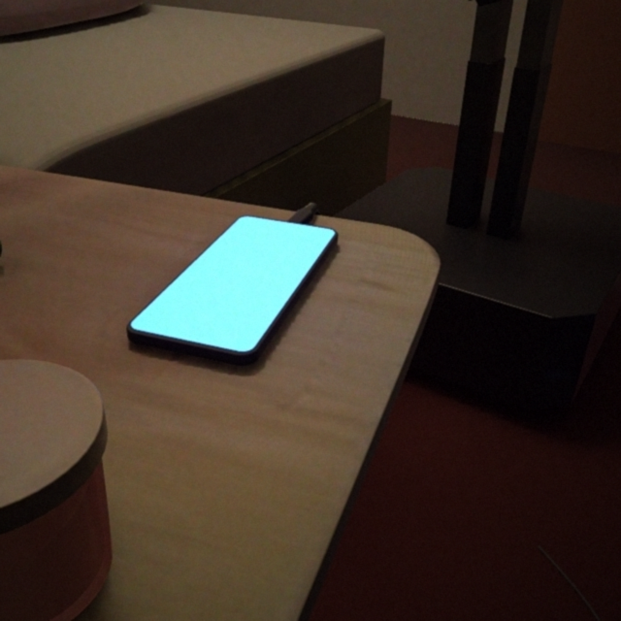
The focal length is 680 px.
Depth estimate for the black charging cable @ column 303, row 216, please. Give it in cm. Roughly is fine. Roughly 48 centimetres from the viewpoint.
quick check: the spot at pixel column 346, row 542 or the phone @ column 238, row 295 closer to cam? The phone @ column 238, row 295 is closer to the camera.
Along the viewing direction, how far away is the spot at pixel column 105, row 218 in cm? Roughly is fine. Estimated at 49 centimetres.
